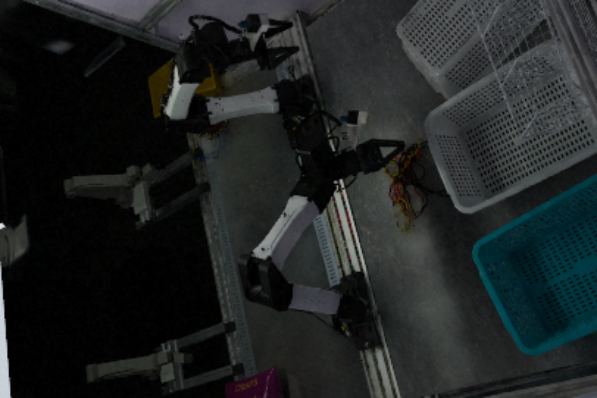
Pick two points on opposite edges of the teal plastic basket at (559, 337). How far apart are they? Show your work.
Real span ≈ 26.2 cm
Edge pixels: (540, 205), (595, 330)
Span in the image = √((595 - 540)² + (330 - 205)²) = 137 px
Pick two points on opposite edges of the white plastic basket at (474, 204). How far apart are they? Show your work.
Real span ≈ 26.7 cm
Edge pixels: (482, 78), (535, 184)
Span in the image = √((535 - 482)² + (184 - 78)²) = 119 px
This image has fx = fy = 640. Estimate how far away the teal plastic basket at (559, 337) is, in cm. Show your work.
Depth = focal length · real span / span in the image = 640 · 26.2 / 137 = 122.4 cm
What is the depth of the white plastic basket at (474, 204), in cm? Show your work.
Depth = focal length · real span / span in the image = 640 · 26.7 / 119 = 143.6 cm
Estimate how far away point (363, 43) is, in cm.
178.2
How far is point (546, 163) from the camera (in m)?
1.415
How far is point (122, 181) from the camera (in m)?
2.135
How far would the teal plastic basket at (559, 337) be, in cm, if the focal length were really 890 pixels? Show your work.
Depth = focal length · real span / span in the image = 890 · 26.2 / 137 = 170.2 cm
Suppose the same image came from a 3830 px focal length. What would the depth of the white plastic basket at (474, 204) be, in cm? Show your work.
Depth = focal length · real span / span in the image = 3830 · 26.7 / 119 = 859.3 cm
